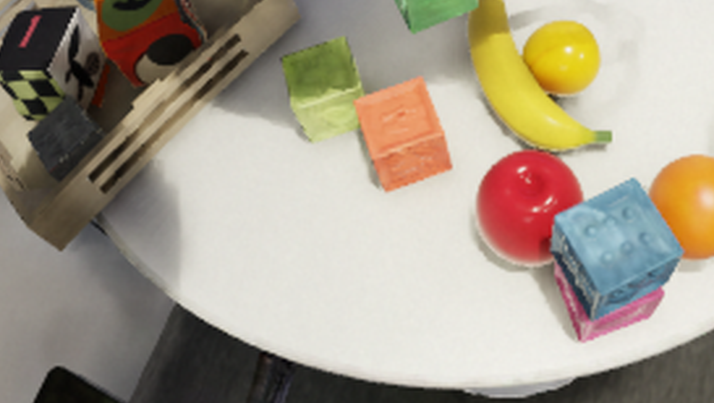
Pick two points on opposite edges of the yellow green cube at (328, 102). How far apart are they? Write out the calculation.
True span ~ 7.3 cm
Endpoints: (310, 47), (339, 134)
Span in the image = sqrt((339 - 310)**2 + (134 - 47)**2) = 92 px
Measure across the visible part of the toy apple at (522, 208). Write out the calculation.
True span ~ 7.5 cm
Endpoints: (498, 256), (551, 154)
Span in the image = sqrt((551 - 498)**2 + (256 - 154)**2) = 115 px
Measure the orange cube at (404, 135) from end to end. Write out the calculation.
True span ~ 7.2 cm
Endpoints: (388, 89), (420, 180)
Span in the image = sqrt((420 - 388)**2 + (180 - 89)**2) = 96 px
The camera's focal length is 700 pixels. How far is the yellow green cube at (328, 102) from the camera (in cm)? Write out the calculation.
Depth = focal length * true span / span in the image = 700 * 7.3 / 92 = 55.5 cm
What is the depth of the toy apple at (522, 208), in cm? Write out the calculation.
Depth = focal length * true span / span in the image = 700 * 7.5 / 115 = 45.7 cm
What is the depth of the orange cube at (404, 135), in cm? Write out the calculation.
Depth = focal length * true span / span in the image = 700 * 7.2 / 96 = 52.5 cm
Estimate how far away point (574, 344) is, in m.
0.446
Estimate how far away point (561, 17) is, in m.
0.588
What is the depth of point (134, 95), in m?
0.594
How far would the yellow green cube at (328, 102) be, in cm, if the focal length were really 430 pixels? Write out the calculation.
Depth = focal length * true span / span in the image = 430 * 7.3 / 92 = 34.1 cm
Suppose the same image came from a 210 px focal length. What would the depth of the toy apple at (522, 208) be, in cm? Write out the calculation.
Depth = focal length * true span / span in the image = 210 * 7.5 / 115 = 13.7 cm
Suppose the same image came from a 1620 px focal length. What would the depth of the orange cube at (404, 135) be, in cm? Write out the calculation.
Depth = focal length * true span / span in the image = 1620 * 7.2 / 96 = 121.5 cm
